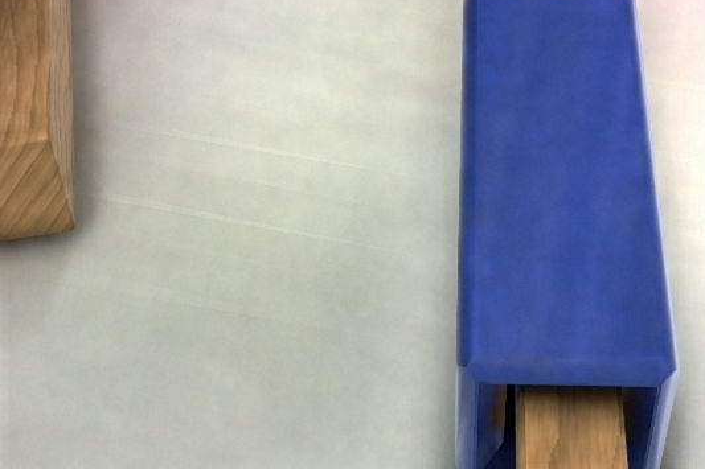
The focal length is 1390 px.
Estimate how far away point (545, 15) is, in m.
0.266
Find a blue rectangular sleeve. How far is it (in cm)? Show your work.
Location: (568, 83)
Edge pixels: (459, 225), (662, 225)
Size in the image = 662 - 459 = 203 px
Actual size ≈ 3.4 cm
Distance from the camera = focal length × actual size / size in the image = 1390 × 3.4 / 203 = 23.3 cm
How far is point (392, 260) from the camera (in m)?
0.268
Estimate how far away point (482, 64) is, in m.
0.256
